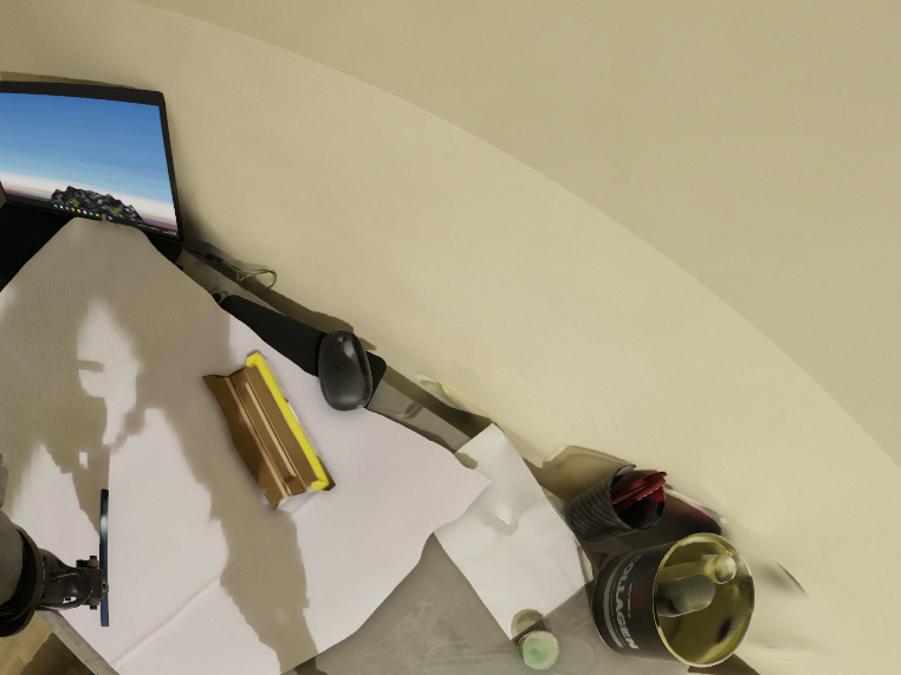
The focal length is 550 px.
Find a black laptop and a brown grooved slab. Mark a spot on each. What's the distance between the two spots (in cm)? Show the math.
Black laptop: at (37, 151), depth ≈ 57.8 cm
Brown grooved slab: at (247, 390), depth ≈ 61.1 cm
Difference across the image ≈ 46.0 cm
Depth difference = 61.1 - 57.8 = 3.3 cm
Straight-line distance = √(difference across the image² + depth difference²) = √(46.0² + 3.3²) = 46.1 cm
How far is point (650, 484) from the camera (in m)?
0.503
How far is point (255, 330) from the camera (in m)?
0.645
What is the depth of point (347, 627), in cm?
52.5
